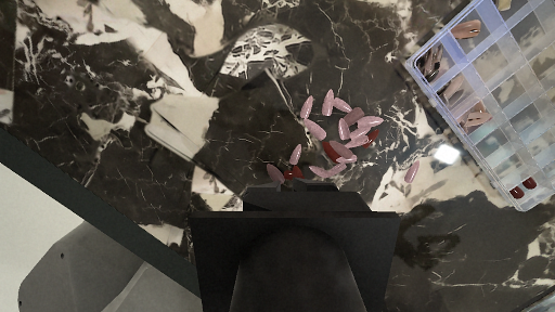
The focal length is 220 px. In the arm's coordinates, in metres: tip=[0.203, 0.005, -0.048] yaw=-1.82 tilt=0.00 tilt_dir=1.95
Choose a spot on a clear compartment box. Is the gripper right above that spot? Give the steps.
Clear compartment box: pixel (507, 83)
Where the gripper would land: (285, 178)
Error right in the image ≈ 0.199 m
Error up in the image ≈ 0.091 m
Image right, in the arm's axes = (cos(yaw), sin(yaw)) = (cos(-1.82), sin(-1.82)) = (-0.247, -0.969)
Image up, in the arm's axes = (-sin(yaw), cos(yaw)) = (0.969, -0.247)
Move = error right × image right + error up × image up = 0.199 × (-0.247, -0.969) + 0.091 × (0.969, -0.247) = (0.039, -0.215) m
New position = tip + move = (0.203, 0.005) + (0.039, -0.215) = (0.242, -0.210) m
Distance to move = √(0.039² + (-0.215)²) = 0.219 m
Lined up (within 0.02 m)? 0.219 ≥ 0.02, so no
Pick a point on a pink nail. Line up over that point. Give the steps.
Pink nail: pixel (319, 134)
Where the gripper would land: (285, 178)
Error right in the image ≈ 0.032 m
Error up in the image ≈ 0.045 m
Image right, in the arm's axes = (cos(yaw), sin(yaw)) = (cos(-1.82), sin(-1.82)) = (-0.247, -0.969)
Image up, in the arm's axes = (-sin(yaw), cos(yaw)) = (0.969, -0.247)
Move = error right × image right + error up × image up = 0.032 × (-0.247, -0.969) + 0.045 × (0.969, -0.247) = (0.036, -0.042) m
New position = tip + move = (0.203, 0.005) + (0.036, -0.042) = (0.239, -0.037) m
Distance to move = √(0.036² + (-0.042)²) = 0.055 m
Lined up already (within 0.02 m)? 0.055 ≥ 0.02, so no
